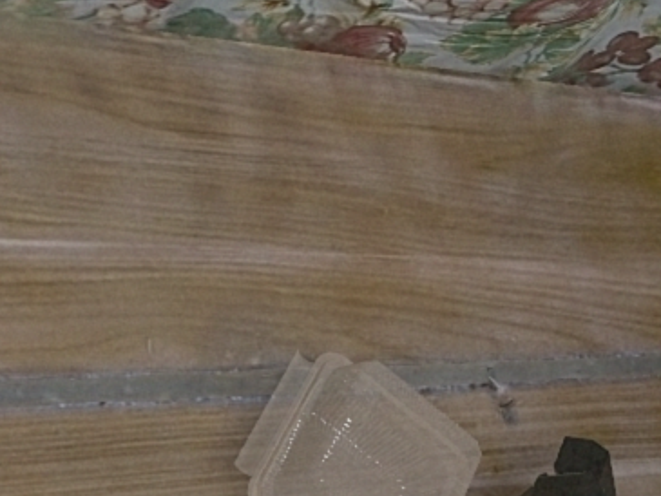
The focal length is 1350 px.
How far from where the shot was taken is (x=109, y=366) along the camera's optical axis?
0.821 meters

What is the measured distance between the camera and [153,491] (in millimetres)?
799

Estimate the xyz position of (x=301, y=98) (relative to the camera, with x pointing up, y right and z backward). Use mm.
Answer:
(110, -22, -1012)

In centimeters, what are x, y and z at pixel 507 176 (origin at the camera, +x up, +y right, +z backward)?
(5.6, 14.1, -109.8)

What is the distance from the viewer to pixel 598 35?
3.861 feet

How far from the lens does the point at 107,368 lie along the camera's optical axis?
0.820m

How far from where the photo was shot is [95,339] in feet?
2.704

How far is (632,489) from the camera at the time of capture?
3.341 ft

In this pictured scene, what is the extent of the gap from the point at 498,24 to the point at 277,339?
0.328 metres

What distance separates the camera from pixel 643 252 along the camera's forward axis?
1148 millimetres

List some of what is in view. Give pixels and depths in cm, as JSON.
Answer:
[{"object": "clear clamshell container", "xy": [350, 426], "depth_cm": 79.1}]

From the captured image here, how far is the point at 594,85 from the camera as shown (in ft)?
4.184
